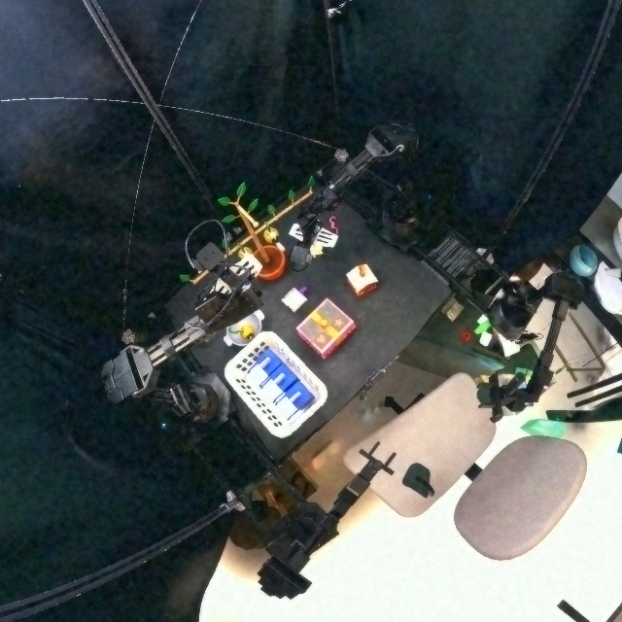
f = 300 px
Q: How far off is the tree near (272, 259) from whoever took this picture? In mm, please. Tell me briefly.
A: About 1028 mm from the camera.
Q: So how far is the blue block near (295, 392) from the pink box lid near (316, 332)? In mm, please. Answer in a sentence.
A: I get 189 mm.
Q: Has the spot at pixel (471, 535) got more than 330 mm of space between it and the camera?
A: yes
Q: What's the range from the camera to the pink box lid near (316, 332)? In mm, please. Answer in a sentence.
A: The depth is 914 mm.
